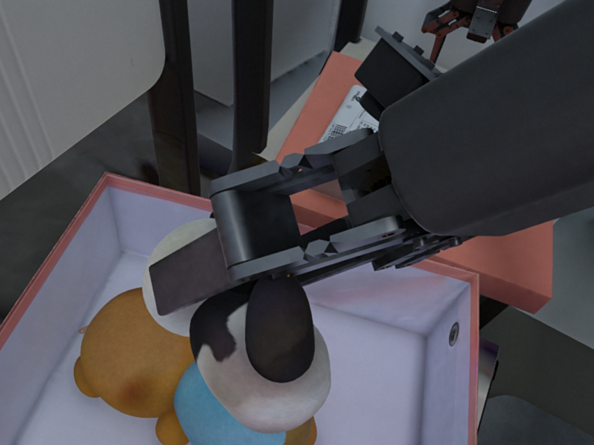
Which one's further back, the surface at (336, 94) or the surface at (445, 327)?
The surface at (336, 94) is the farther one.
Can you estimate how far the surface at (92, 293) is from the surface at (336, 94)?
Around 391 millimeters, point to point.
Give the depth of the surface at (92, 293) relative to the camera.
Depth: 477 millimeters.
